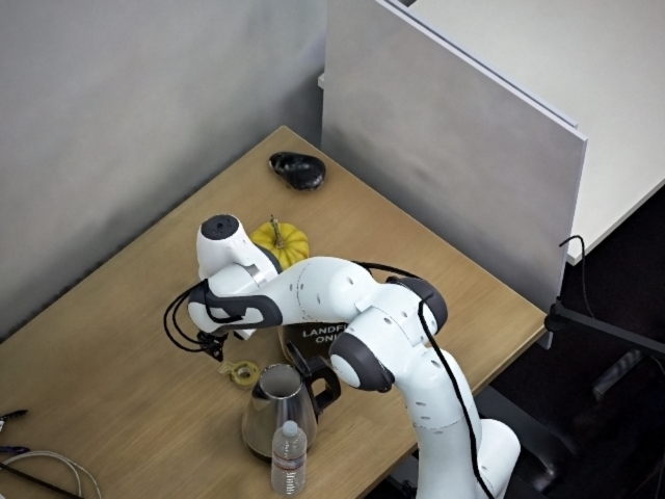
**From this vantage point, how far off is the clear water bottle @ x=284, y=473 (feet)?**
14.4 ft.

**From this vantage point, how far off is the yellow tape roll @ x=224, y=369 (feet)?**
15.2 ft.

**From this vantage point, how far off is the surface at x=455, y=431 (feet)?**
12.9 ft.

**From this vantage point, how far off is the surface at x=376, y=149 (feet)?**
16.1 ft.

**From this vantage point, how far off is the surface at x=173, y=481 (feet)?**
14.7 ft.

